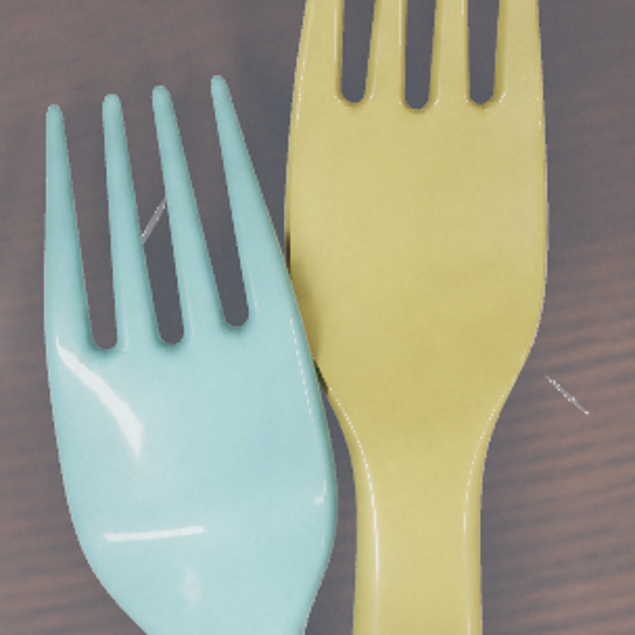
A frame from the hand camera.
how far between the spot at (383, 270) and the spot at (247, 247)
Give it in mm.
14mm
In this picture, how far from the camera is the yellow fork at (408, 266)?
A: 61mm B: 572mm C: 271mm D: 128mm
D
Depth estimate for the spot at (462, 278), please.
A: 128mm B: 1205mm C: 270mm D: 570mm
A
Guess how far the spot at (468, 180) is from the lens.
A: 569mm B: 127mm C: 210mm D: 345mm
B
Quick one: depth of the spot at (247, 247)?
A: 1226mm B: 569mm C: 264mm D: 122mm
D
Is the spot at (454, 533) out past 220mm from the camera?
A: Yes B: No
B
